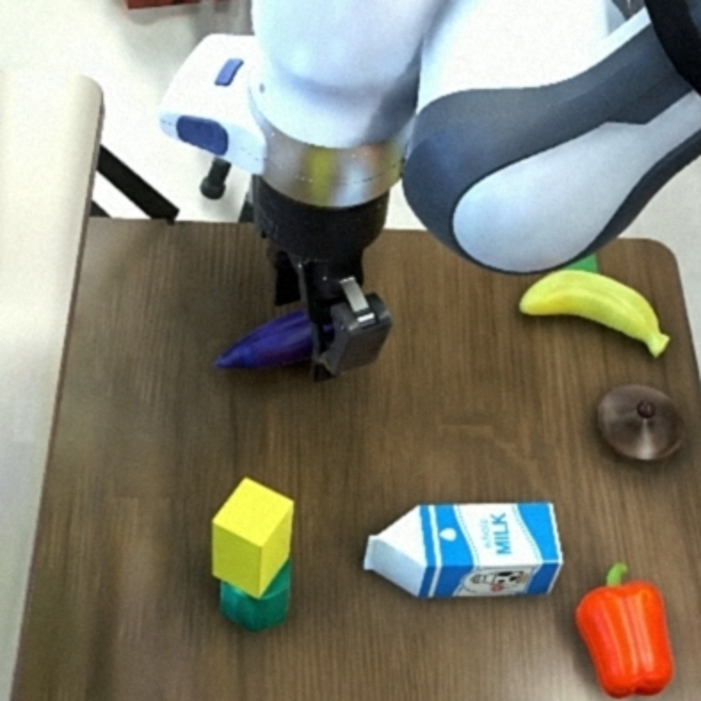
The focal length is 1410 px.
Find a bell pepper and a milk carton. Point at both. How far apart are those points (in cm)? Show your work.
Bell pepper: pixel (644, 659), depth ≈ 75.5 cm
Milk carton: pixel (433, 539), depth ≈ 78.9 cm
Gap across the image ≈ 12.5 cm
Depth gap = 78.9 − 75.5 = 3.4 cm
Straight-line distance = √(gap across the image² + depth gap²) = √(12.5² + 3.4²) = 13.0 cm
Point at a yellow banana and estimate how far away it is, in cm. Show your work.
Pixel: (584, 292)
Edges: (535, 284), (658, 326)
Size in the image = √((658 − 535)² + (326 − 284)²) = 130 px
Physical size ≈ 8.3 cm
Depth = focal length × physical size / size in the image = 1410 × 8.3 / 130 = 90.0 cm
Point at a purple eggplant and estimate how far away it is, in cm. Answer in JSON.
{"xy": [274, 335], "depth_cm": 88.5}
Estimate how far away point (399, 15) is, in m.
0.628
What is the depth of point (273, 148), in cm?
70.8
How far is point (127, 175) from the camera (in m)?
0.939
